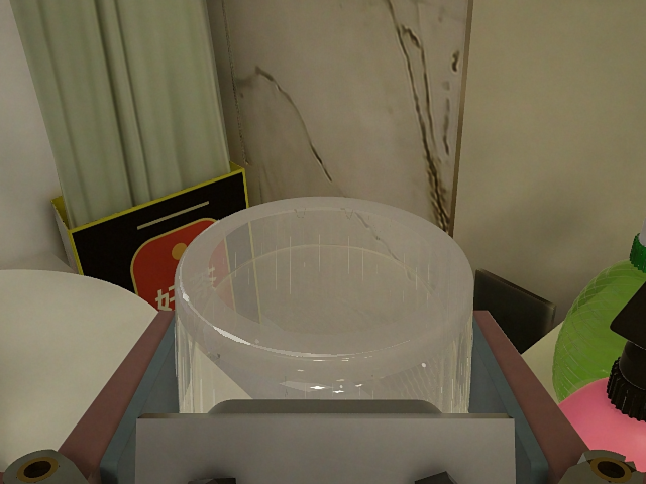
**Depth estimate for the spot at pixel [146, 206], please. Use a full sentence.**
The distance from the camera to the spot at pixel [146, 206] is 83.6 cm.

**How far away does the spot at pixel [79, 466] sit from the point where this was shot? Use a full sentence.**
The estimated depth of the spot at pixel [79, 466] from the camera is 10.7 cm.

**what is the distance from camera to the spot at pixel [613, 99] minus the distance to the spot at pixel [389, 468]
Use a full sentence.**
The camera's distance to the spot at pixel [613, 99] is greater than its distance to the spot at pixel [389, 468] by 45.8 cm.

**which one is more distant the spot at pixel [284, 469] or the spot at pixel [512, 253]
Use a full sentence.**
Between the spot at pixel [284, 469] and the spot at pixel [512, 253], the more distant from the lens is the spot at pixel [512, 253].

